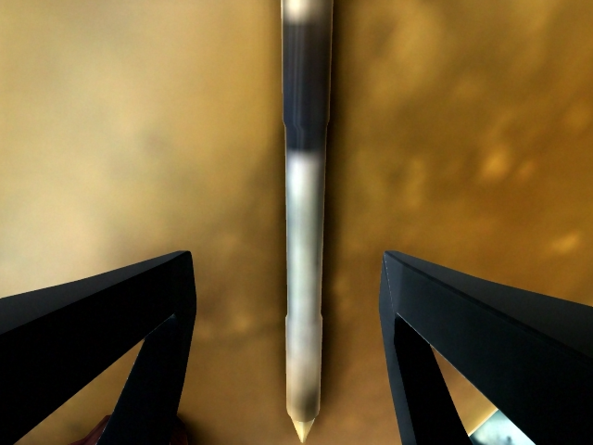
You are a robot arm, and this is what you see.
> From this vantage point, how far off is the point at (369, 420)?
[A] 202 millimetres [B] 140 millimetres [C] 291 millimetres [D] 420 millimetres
[B]
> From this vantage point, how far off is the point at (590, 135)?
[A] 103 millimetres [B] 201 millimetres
[A]
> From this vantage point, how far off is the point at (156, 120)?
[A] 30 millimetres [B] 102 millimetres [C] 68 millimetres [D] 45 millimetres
[B]
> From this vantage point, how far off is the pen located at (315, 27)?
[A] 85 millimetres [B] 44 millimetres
[A]
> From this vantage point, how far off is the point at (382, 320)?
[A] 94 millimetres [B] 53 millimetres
[A]
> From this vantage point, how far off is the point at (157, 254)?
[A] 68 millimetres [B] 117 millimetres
[B]
